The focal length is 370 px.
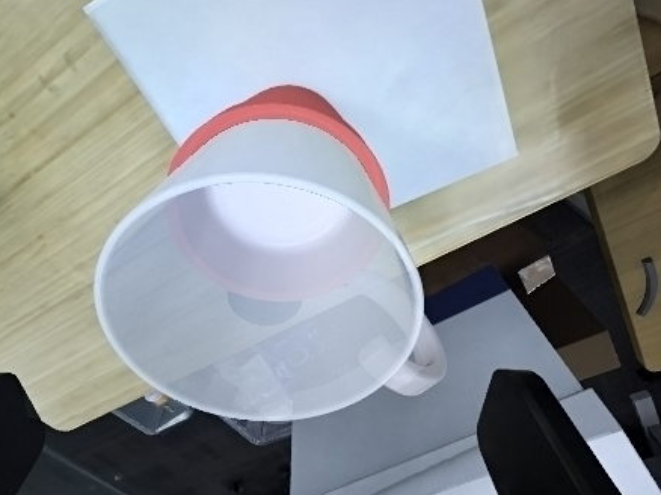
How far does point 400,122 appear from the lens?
7.47 inches

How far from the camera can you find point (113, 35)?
0.516 feet

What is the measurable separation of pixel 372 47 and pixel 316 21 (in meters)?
0.029

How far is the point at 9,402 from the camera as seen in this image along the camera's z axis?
0.066 metres

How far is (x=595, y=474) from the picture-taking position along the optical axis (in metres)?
0.056

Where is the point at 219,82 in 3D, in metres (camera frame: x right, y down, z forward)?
(-0.056, -0.083, 0.172)

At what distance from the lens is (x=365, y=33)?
16.4cm

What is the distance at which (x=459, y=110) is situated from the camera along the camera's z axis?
0.616ft

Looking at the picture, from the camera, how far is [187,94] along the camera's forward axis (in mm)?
175

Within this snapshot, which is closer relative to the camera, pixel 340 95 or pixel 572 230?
pixel 340 95

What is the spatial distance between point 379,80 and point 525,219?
763 mm

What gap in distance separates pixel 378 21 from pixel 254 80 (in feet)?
0.212

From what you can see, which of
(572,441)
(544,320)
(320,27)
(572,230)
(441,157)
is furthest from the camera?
(572,230)

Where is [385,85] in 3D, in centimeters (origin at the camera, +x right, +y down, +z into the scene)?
(2.7, -8.2, 17.8)

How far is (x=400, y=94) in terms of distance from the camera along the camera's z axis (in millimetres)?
181

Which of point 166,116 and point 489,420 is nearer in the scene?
point 489,420

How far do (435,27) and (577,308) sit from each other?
2.898 ft
